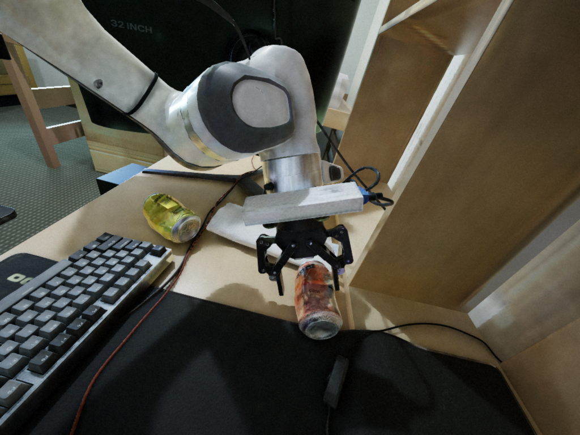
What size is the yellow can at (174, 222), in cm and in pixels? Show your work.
Physical span ~ 12.3 cm
Edges: (145, 200), (194, 236)
Apparent span = sqrt((194 - 145)**2 + (236 - 200)**2) = 61 px
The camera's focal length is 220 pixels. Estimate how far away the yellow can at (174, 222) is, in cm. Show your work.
Distance = focal length * physical span / apparent span = 220 * 12.3 / 61 = 44.4 cm
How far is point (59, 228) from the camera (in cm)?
42.1
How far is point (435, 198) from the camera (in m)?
0.313
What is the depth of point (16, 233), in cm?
126.7
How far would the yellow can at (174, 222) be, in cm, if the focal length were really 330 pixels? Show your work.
Distance = focal length * physical span / apparent span = 330 * 12.3 / 61 = 66.5 cm
